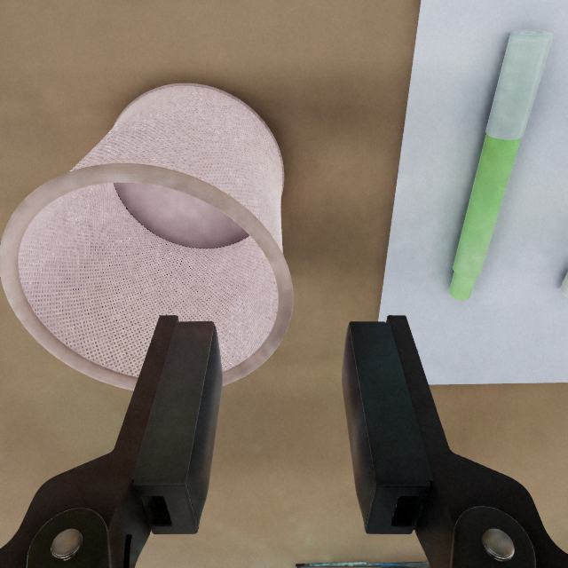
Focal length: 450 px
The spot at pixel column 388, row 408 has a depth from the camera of 0.09 m.
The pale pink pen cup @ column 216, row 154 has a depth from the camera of 0.14 m.
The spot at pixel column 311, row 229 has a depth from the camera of 0.23 m.
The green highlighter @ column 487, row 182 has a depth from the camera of 0.20 m.
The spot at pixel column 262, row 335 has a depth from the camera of 0.16 m.
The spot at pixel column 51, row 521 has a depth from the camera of 0.07 m.
